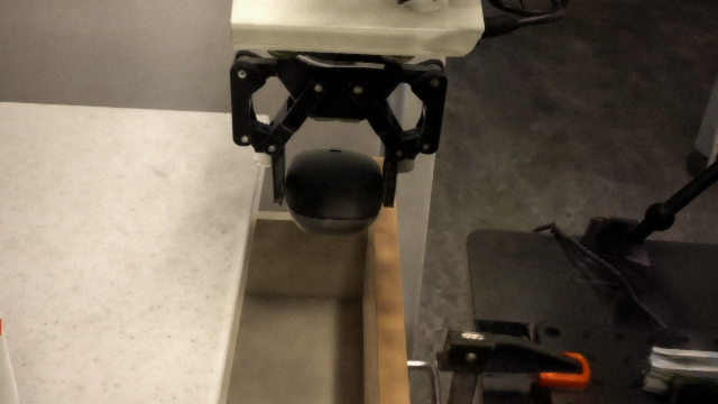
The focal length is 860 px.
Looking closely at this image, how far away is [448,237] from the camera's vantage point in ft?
6.868

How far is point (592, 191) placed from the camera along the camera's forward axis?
2308 mm

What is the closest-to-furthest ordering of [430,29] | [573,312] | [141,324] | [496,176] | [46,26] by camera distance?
[430,29] < [141,324] < [573,312] < [46,26] < [496,176]

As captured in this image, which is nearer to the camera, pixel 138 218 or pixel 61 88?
pixel 138 218

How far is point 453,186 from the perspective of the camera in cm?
228.7

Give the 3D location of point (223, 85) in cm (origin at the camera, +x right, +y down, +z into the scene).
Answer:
(-12.4, -10.6, 78.9)

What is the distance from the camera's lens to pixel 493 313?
691 mm

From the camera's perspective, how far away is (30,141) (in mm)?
666

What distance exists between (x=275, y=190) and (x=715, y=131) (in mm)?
1967

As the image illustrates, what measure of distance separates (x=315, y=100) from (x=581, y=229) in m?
1.706

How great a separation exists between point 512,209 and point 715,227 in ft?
1.697

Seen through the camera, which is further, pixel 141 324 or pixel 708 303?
pixel 708 303

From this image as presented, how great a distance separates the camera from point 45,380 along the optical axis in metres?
0.461

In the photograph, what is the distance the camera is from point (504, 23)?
46.0cm

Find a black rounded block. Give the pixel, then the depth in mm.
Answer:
[347,184], 583 mm

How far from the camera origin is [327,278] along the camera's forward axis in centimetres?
76.7

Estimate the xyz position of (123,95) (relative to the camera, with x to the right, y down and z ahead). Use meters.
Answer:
(-0.217, -0.098, 0.794)

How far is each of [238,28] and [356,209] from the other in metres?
0.166
